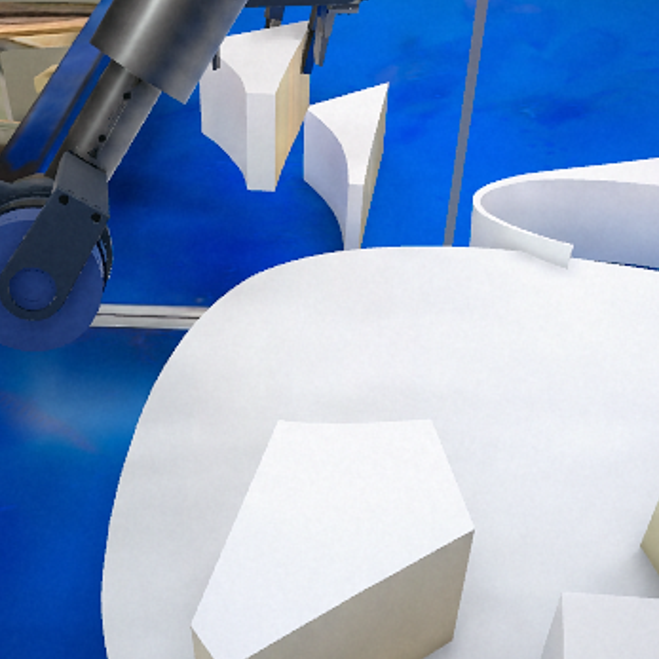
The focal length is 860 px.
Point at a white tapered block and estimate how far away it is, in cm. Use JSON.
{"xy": [340, 162], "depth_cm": 109.5}
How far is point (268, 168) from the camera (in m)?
0.91
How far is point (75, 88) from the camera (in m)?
1.14
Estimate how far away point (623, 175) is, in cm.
101.5
